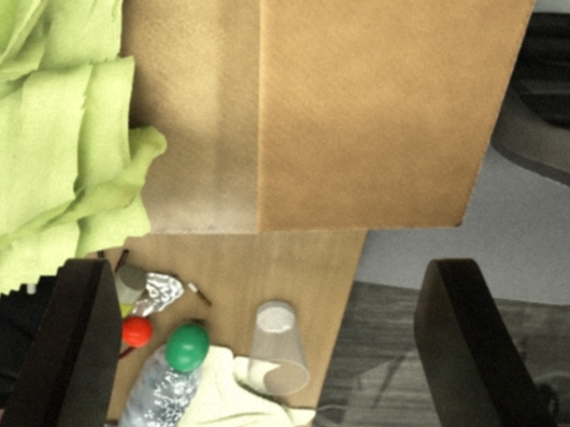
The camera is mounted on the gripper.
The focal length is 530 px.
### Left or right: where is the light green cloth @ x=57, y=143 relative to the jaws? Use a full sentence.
The side of the gripper that the light green cloth @ x=57, y=143 is on is the left.

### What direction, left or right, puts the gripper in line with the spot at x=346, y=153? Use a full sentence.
Relative to the end effector, the spot at x=346, y=153 falls on the right.

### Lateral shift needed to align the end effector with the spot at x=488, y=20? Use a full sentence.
The horizontal offset in the image from the tool tip to the spot at x=488, y=20 is 11.0 centimetres to the right.

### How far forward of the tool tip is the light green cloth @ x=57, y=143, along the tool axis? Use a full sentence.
Counting only the direction the gripper points, the light green cloth @ x=57, y=143 is ahead of the jaw tips by 11.6 centimetres.

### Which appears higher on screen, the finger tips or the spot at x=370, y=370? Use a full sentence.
In the photo, the finger tips appear higher than the spot at x=370, y=370.

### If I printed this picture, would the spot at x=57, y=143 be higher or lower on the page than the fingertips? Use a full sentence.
The spot at x=57, y=143 is higher in the picture.

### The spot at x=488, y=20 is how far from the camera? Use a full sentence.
The range from the camera to the spot at x=488, y=20 is 24.9 centimetres.

